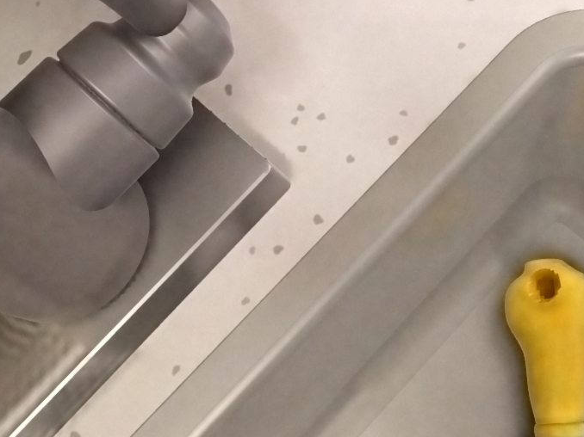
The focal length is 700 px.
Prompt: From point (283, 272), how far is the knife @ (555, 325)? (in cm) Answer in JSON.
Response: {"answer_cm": 9}

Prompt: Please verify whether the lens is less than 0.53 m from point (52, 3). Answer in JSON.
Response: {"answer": true}

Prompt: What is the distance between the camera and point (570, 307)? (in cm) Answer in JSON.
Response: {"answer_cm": 20}

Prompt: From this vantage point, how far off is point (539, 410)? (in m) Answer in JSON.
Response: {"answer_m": 0.20}

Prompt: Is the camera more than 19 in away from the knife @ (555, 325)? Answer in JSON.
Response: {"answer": false}

